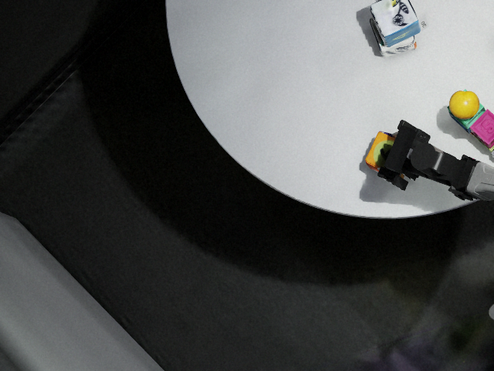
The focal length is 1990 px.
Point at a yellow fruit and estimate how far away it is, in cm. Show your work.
Location: (461, 99)
Opposite edges: (449, 104), (479, 104)
Size in the image = 479 - 449 = 30 px
Real size: about 6.2 cm
Depth = focal length * real size / size in the image = 1990 * 6.2 / 30 = 411.3 cm
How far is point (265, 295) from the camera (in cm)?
500.1
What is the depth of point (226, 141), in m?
4.33
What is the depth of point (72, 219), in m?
5.12
